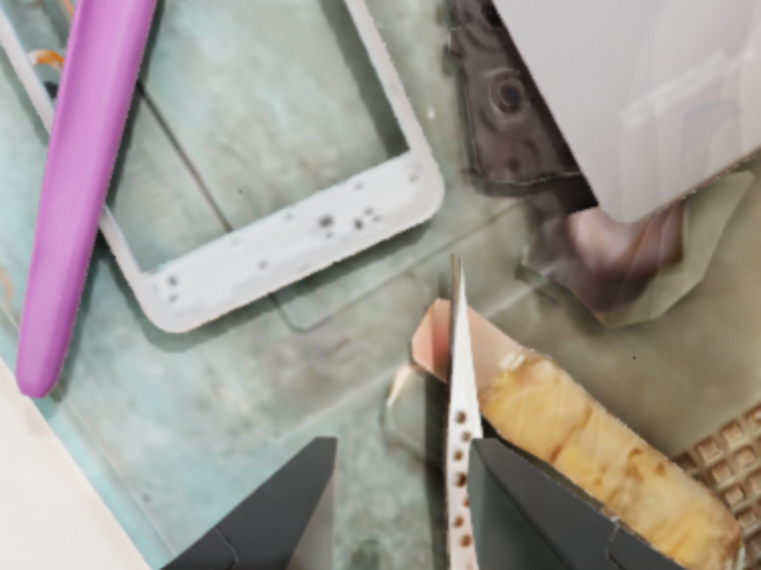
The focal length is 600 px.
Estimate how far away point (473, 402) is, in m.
0.140
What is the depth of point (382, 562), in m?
0.155
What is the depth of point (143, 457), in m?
0.147
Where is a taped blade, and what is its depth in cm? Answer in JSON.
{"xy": [672, 510], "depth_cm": 15.4}
